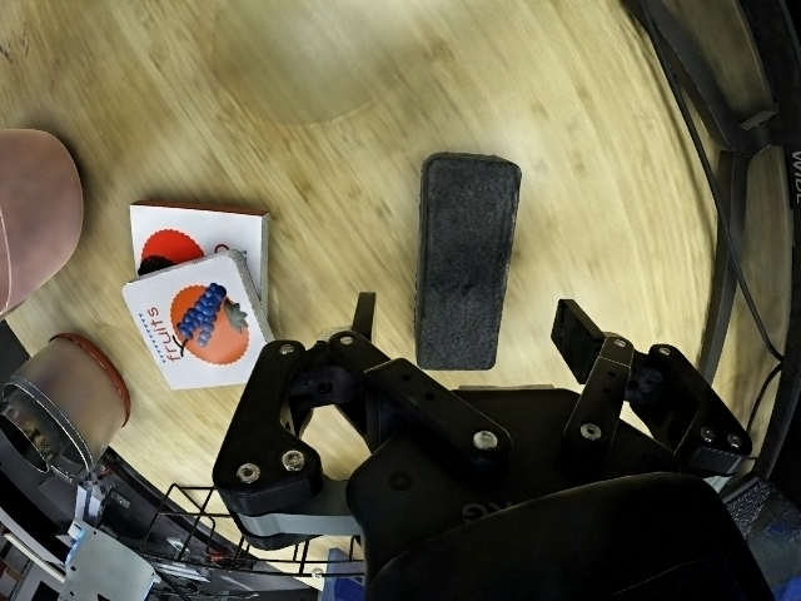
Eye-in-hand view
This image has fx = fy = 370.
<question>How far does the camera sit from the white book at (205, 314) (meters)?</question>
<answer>0.209 meters.</answer>
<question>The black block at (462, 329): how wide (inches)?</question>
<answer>That'd be about 2.0 inches.</answer>
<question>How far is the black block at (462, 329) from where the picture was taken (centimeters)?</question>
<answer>Somewhere near 20.8 centimeters.</answer>
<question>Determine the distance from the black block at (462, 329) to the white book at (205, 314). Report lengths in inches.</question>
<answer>That's roughly 6.2 inches.</answer>
